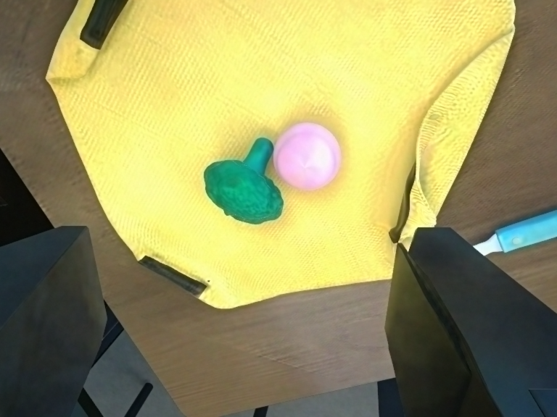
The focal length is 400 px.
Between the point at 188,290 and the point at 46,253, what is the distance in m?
0.263

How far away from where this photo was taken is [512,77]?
234mm

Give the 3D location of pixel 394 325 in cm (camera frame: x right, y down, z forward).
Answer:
(2.0, 2.0, 7.0)

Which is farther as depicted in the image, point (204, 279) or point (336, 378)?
point (336, 378)

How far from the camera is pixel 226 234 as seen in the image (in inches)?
12.02

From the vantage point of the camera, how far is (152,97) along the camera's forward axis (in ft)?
0.908

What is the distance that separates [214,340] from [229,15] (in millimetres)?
256

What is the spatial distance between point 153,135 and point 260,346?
0.633 feet

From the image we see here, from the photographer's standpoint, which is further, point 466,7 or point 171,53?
point 171,53

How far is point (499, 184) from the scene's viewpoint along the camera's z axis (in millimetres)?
257

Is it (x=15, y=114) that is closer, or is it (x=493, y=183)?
(x=493, y=183)

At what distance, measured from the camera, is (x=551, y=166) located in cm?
24.7

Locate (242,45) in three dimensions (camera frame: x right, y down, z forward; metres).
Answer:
(-0.023, -0.103, 0.253)

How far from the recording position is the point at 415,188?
243 millimetres

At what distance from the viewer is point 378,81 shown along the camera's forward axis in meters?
0.246

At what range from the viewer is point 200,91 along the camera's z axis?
26.9 cm

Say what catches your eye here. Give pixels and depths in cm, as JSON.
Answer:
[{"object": "green toy broccoli", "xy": [228, 191], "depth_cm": 23.7}, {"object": "pink ball", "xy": [315, 164], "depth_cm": 23.3}]

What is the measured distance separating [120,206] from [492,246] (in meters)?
0.269
